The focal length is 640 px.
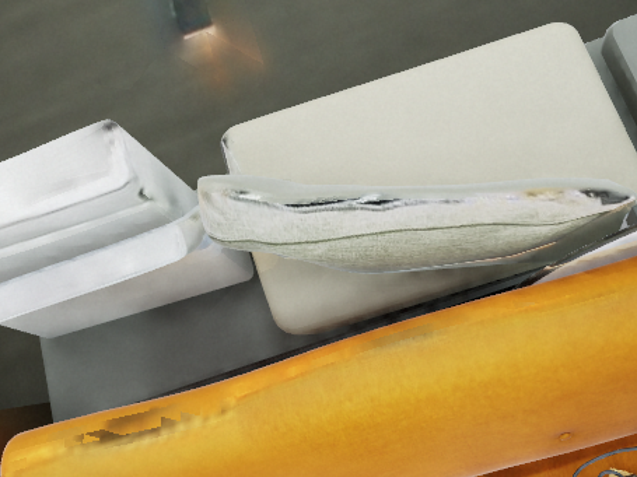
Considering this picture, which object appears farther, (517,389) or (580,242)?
(580,242)

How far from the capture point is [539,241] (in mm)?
1038

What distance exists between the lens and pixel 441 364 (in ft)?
3.37

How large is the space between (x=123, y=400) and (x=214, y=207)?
864 millimetres

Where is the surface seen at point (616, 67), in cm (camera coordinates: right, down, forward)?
(68.2, -39.0, 140.9)

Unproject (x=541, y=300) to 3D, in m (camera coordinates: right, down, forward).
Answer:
(0.350, 0.095, 1.008)

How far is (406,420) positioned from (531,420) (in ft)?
0.70

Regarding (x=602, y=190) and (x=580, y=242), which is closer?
(x=602, y=190)

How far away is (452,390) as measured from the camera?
40.93 inches

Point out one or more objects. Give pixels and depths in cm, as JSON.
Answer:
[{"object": "grey cushion", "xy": [373, 220], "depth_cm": 98.0}]

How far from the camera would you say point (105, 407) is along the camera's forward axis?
167.6cm

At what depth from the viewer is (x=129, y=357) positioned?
1678 millimetres

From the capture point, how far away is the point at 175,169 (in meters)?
2.12

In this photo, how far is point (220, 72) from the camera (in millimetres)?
2135

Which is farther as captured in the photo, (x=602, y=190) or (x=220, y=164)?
(x=220, y=164)

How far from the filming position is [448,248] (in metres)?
1.04

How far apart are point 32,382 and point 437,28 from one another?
5.651ft

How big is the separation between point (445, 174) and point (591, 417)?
51.6 cm
